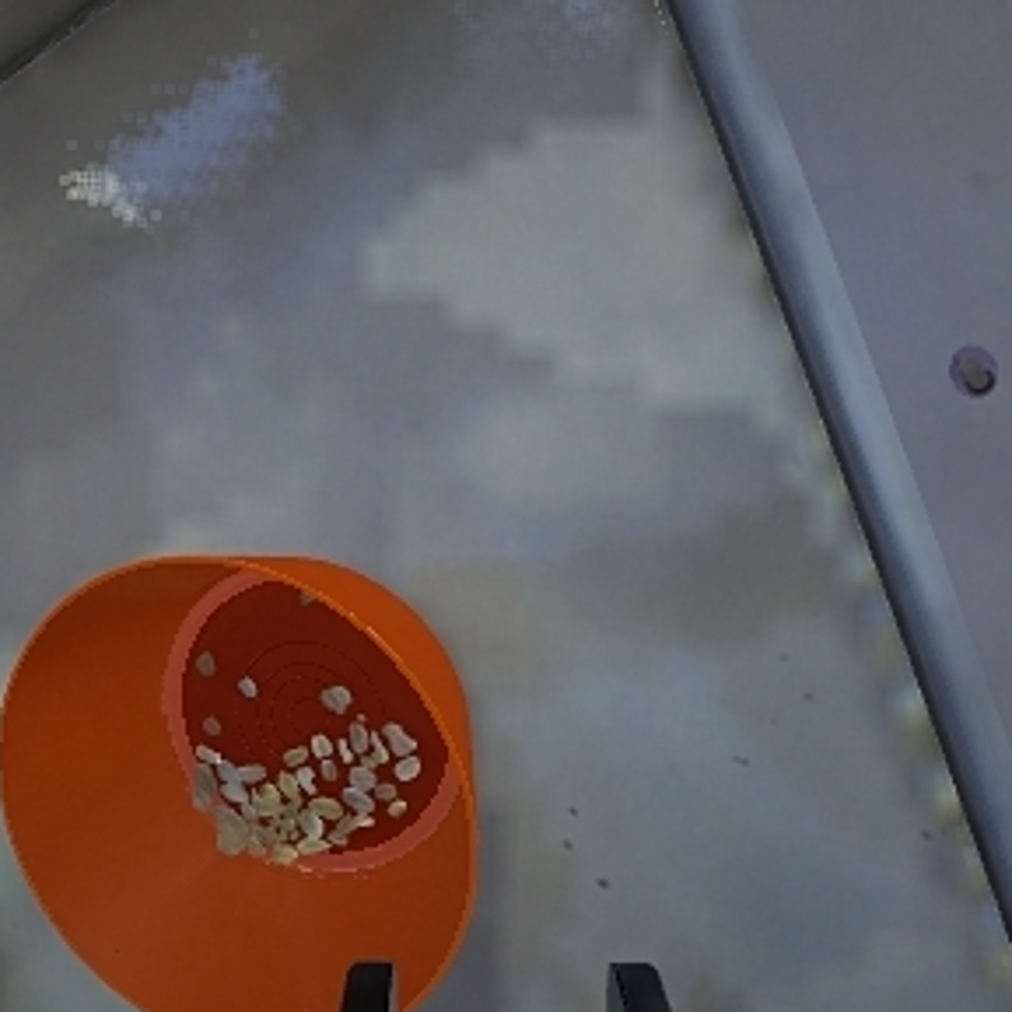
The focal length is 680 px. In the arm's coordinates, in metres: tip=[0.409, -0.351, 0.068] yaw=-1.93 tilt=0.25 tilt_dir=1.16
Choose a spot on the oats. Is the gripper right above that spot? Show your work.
Oats: at (323, 807)
Where the gripper would land: (563, 741)
Error right in the image ≈ -0.067 m
Error up in the image ≈ -0.025 m
Image right, in the arm's axes = (cos(yaw), sin(yaw)) = (cos(-1.93), sin(-1.93)) = (-0.352, -0.936)
Image up, in the arm's axes = (-sin(yaw), cos(yaw)) = (0.936, -0.352)
Move = error right × image right + error up × image up = -0.067 × (-0.352, -0.936) + (-0.025) × (0.936, -0.352) = (0.000, 0.072) m
New position = tip + move = (0.409, -0.351) + (0.000, 0.072) = (0.409, -0.279) m
Distance to move = √(0.000² + 0.072²) = 0.072 m
Lined up (within 0.02 m)? 0.072 ≥ 0.02, so no
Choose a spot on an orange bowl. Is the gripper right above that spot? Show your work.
Orange bowl: at (131, 646)
Where the gripper would land: (563, 741)
Error right in the image ≈ -0.117 m
Error up in the image ≈ 0.023 m
Image right, in the arm's axes = (cos(yaw), sin(yaw)) = (cos(-1.93), sin(-1.93)) = (-0.352, -0.936)
Image up, in the arm's axes = (-sin(yaw), cos(yaw)) = (0.936, -0.352)
Move = error right × image right + error up × image up = -0.117 × (-0.352, -0.936) + 0.023 × (0.936, -0.352) = (0.063, 0.101) m
New position = tip + move = (0.409, -0.351) + (0.063, 0.101) = (0.472, -0.250) m
Distance to move = √(0.063² + 0.101²) = 0.119 m
Lined up (within 0.02 m)? 0.119 ≥ 0.02, so no
